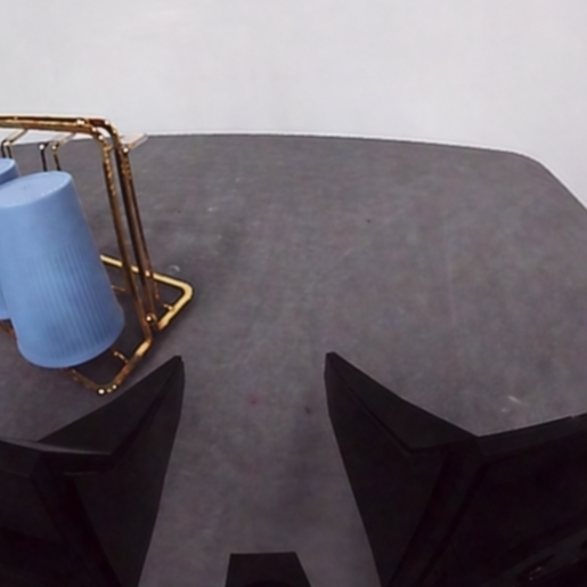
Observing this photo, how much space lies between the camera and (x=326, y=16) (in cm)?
51.5

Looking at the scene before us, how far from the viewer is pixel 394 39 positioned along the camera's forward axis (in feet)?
1.745

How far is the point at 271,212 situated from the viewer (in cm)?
44.7

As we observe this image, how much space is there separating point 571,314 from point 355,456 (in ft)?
1.119

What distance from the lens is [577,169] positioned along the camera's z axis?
65.0cm

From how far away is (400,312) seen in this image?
1.071ft

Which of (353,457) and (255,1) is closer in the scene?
(353,457)

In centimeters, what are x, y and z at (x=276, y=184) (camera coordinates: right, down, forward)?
(-2.2, -14.6, 50.3)

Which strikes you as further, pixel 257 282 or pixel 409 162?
pixel 409 162

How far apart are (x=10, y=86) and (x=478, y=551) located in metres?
0.965

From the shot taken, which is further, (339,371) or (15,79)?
(15,79)

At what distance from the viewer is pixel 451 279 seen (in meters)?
0.359

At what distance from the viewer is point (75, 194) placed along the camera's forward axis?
0.197 meters

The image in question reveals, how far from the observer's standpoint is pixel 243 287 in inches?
13.68

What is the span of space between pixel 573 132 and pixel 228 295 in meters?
0.752

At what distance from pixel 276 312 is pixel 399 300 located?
4.32 inches

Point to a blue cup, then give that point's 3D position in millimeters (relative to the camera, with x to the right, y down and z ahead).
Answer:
(25, 229), at (-142, -30, 170)

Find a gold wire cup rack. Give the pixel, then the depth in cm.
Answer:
(121,156), 20.1 cm

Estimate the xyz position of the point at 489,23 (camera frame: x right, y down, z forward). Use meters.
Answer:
(0.353, -0.442, 0.490)
